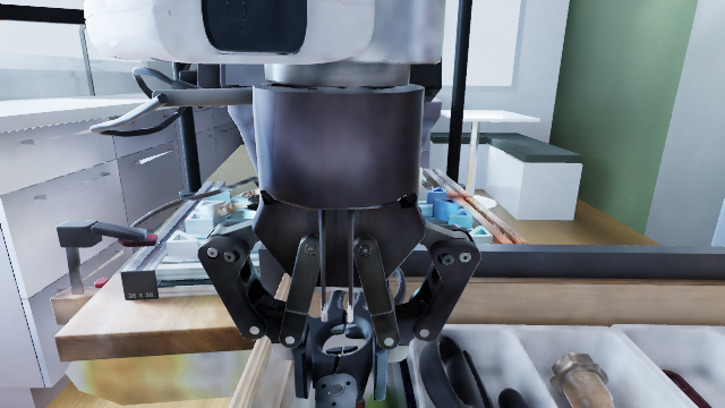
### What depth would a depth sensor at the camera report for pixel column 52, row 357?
It's 47.7 inches away.

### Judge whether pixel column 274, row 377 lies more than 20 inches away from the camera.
no

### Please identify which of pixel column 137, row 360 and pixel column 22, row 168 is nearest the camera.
Pixel column 137, row 360, it seems.

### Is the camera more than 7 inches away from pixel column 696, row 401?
yes

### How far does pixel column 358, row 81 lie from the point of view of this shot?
The depth is 5.8 inches.

